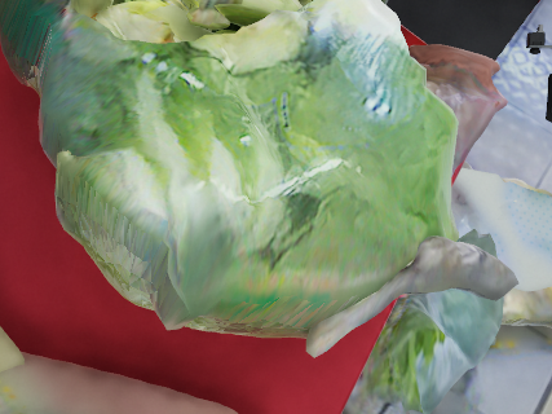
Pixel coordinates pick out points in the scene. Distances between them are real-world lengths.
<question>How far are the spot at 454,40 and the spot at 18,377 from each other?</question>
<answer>39.8 in</answer>
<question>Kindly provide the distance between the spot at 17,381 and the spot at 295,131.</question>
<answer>14.3 in</answer>
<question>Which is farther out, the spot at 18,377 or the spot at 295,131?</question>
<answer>The spot at 18,377</answer>
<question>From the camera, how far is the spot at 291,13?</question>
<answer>26.4 in</answer>
